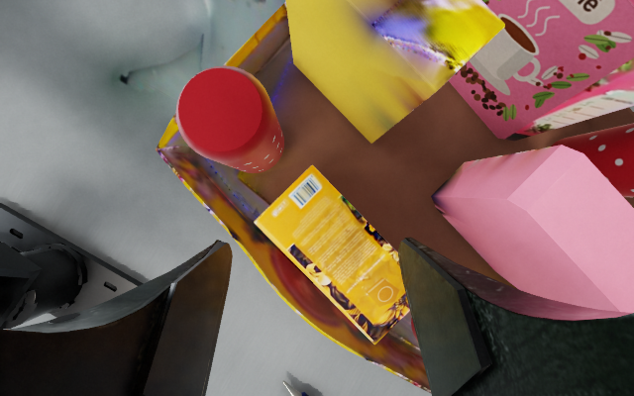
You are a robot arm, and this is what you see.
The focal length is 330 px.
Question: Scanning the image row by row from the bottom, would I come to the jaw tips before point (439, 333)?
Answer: No.

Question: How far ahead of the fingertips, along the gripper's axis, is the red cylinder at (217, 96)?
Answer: 8.8 cm.

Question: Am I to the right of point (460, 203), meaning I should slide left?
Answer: No.

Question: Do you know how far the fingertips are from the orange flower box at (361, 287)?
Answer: 11.8 cm.

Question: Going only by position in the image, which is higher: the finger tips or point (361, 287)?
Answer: The finger tips.

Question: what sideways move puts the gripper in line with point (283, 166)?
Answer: 2.7 cm to the left.

